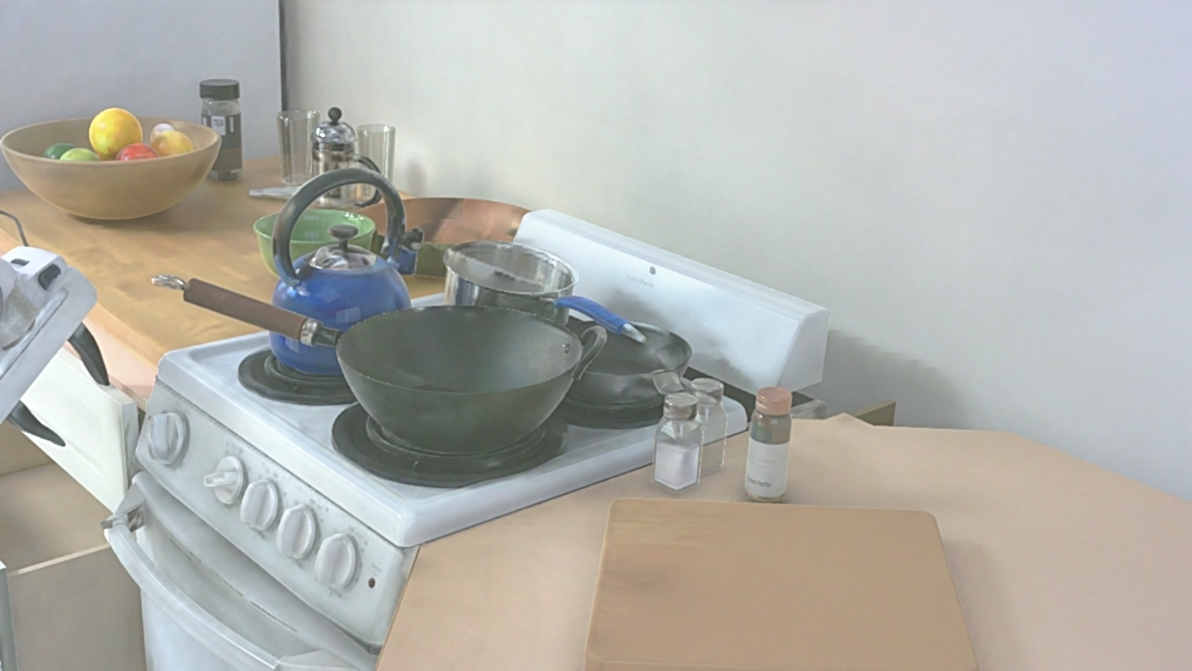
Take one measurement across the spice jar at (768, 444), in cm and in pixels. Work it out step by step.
Physical size ≈ 11.3 cm
Edge pixels: (763, 502), (774, 386)
Apparent size = √((774 − 763)² + (502 − 386)²) = 117 px
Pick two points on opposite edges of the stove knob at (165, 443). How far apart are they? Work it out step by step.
Physical size ≈ 5.4 cm
Edge pixels: (165, 413), (165, 463)
Apparent size = 463 − 413 = 50 px
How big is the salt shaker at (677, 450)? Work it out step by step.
Physical size ≈ 9.8 cm
Edge pixels: (674, 492), (682, 393)
Apparent size = √((682 − 674)² + (492 − 393)²) = 99 px
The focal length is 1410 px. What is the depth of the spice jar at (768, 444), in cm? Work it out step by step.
Distance from the camera = focal length × physical size / apparent size = 1410 × 11.3 / 117 = 136.2 cm
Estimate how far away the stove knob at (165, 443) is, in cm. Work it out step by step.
Distance from the camera = focal length × physical size / apparent size = 1410 × 5.4 / 50 = 152.3 cm
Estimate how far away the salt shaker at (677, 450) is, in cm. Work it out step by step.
Distance from the camera = focal length × physical size / apparent size = 1410 × 9.8 / 99 = 139.6 cm
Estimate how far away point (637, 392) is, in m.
1.472
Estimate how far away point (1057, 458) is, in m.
1.501
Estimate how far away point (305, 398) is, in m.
1.484
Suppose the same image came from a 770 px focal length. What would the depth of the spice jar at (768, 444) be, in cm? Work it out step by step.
Distance from the camera = focal length × physical size / apparent size = 770 × 11.3 / 117 = 74.4 cm
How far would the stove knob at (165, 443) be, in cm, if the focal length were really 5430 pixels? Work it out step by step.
Distance from the camera = focal length × physical size / apparent size = 5430 × 5.4 / 50 = 586.4 cm
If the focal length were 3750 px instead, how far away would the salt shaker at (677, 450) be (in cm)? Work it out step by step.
Distance from the camera = focal length × physical size / apparent size = 3750 × 9.8 / 99 = 371.2 cm
